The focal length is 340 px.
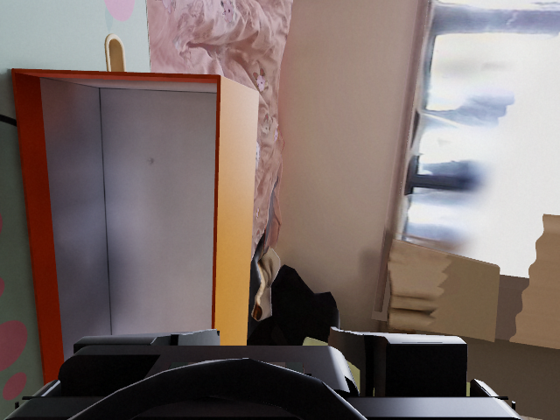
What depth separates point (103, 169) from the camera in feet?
0.897

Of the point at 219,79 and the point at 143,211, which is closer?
the point at 219,79

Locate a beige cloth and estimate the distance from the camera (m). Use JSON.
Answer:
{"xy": [272, 266], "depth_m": 1.460}

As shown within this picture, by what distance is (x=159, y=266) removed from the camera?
28.1 centimetres

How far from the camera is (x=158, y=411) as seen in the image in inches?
2.55

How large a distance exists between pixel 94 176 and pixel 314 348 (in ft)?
0.792

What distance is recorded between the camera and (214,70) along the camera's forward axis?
761 millimetres

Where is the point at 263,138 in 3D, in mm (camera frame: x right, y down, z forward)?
(-52, -227, 1096)

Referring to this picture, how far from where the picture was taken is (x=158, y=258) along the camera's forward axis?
0.918ft

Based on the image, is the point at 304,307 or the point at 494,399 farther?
the point at 304,307

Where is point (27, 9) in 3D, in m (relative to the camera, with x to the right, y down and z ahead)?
(-0.148, -0.118, 0.201)

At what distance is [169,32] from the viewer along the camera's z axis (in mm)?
558

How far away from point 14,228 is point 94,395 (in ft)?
0.565

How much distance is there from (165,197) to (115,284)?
0.309 ft

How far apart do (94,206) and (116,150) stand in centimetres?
4.7

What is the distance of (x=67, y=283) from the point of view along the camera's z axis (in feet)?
0.822

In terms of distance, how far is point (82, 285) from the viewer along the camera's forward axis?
265 millimetres
